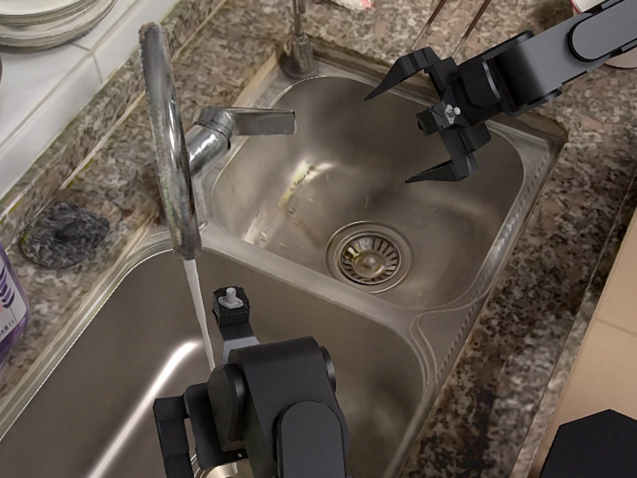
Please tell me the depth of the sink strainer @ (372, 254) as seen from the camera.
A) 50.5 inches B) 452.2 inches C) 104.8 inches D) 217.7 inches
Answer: A
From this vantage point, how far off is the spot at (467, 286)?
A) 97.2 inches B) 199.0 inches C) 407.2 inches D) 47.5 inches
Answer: D
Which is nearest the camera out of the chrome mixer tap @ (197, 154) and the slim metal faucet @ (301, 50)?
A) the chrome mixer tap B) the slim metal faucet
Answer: A
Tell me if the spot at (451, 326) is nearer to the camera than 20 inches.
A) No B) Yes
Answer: A
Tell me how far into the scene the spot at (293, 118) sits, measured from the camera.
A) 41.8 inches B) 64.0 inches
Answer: A
